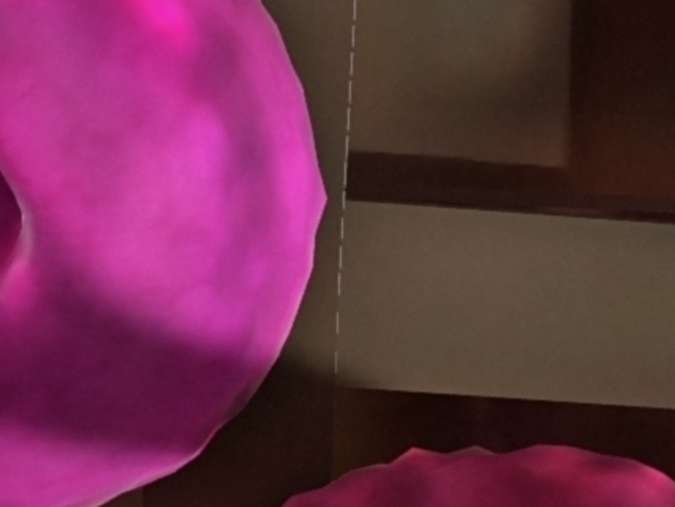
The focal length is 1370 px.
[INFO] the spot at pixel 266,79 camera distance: 0.105 metres.
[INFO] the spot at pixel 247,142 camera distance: 0.101 metres.
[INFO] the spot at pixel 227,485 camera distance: 0.129 metres.
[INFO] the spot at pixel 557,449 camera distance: 0.120 metres.
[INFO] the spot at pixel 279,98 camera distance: 0.106 metres.
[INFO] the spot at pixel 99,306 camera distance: 0.099 metres.
